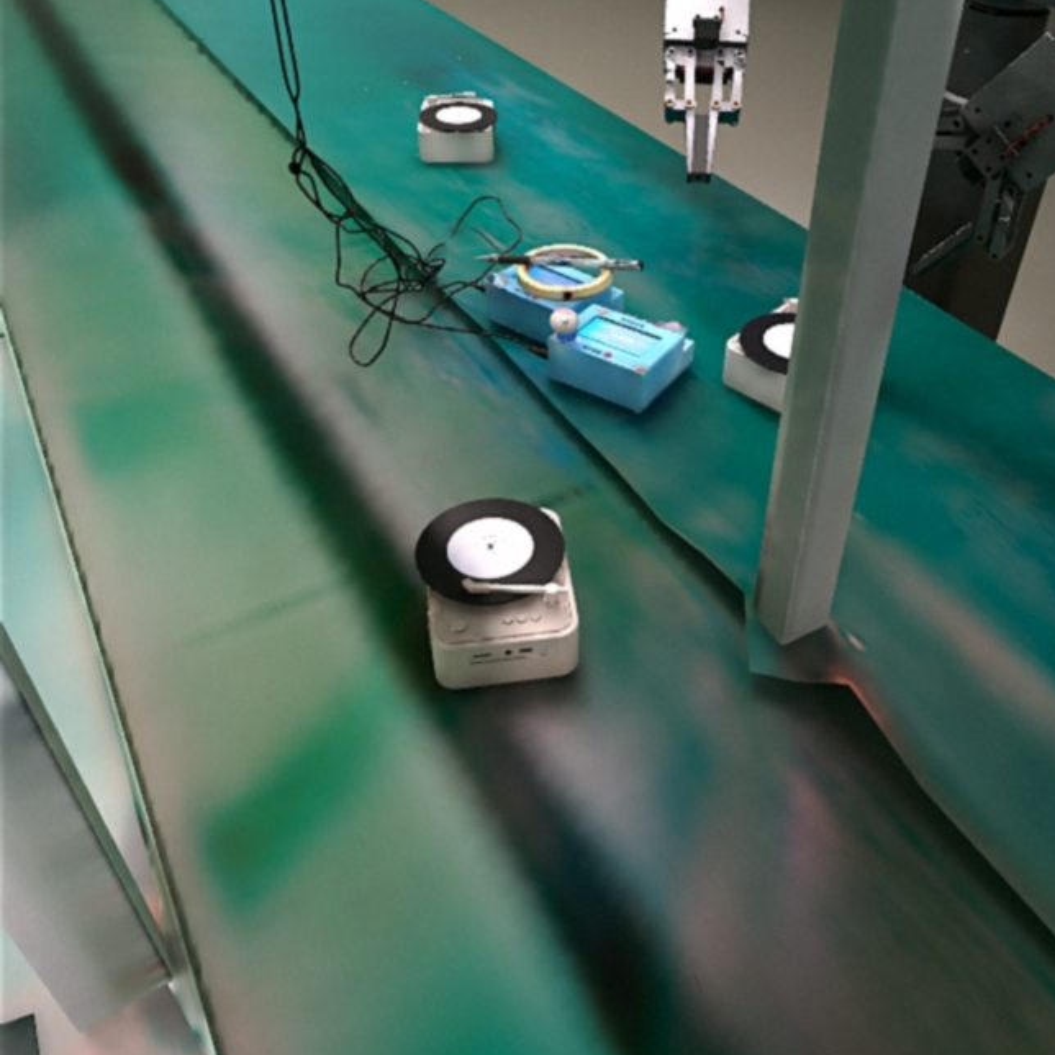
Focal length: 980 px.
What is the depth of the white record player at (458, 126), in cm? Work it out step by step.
Actual span ≈ 9.9 cm
Endpoints: (418, 126), (494, 126)
Span in the image = 494 - 418 = 76 px
Depth = focal length × actual span / span in the image = 980 × 9.9 / 76 = 127.7 cm
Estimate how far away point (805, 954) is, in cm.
52.5
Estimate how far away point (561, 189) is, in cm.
124.8
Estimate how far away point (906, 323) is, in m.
1.017
